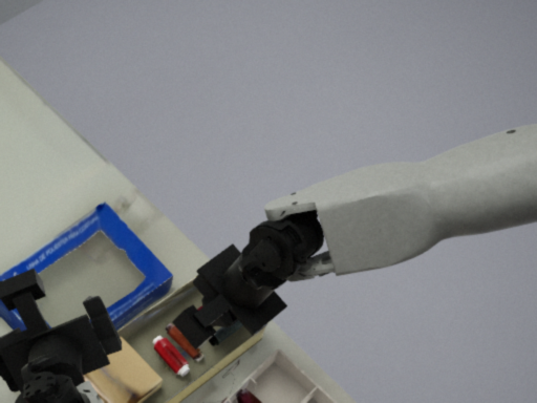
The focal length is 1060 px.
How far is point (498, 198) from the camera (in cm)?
112.0
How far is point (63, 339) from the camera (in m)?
1.147
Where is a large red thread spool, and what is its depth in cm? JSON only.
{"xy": [171, 359], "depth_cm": 132.9}
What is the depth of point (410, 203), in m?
1.128
